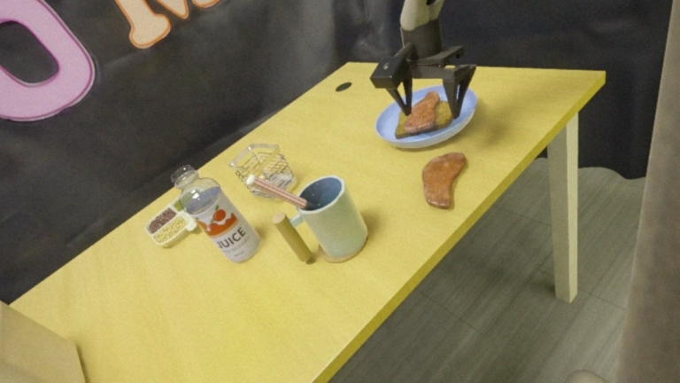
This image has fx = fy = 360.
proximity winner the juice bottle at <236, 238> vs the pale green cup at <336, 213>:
The pale green cup.
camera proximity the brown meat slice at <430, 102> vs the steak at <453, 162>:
The steak.
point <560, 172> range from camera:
0.79 m.
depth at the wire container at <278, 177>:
0.83 m.
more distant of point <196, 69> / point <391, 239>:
Point <196, 69>.
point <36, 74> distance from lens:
0.91 m.
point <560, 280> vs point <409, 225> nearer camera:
Point <409, 225>.
